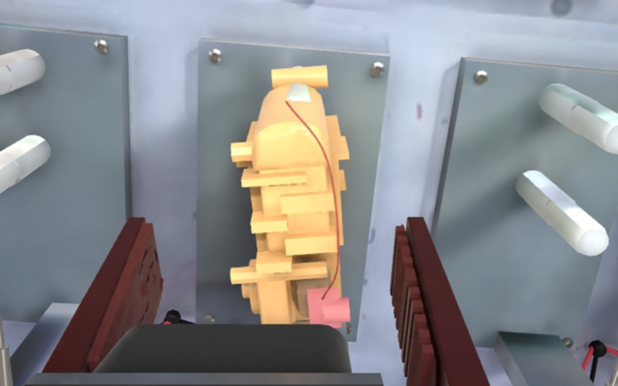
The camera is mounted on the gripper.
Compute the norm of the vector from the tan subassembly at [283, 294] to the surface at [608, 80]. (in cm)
14.4 cm.
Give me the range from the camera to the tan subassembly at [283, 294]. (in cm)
17.0 cm.
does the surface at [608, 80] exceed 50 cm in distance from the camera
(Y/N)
N.
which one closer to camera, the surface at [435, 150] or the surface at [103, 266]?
The surface at [103, 266].
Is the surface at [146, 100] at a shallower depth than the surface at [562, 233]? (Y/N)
N.
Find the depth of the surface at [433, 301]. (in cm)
11.8 cm.
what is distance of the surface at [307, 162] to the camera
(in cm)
15.1 cm.
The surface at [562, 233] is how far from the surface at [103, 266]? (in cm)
14.1 cm.
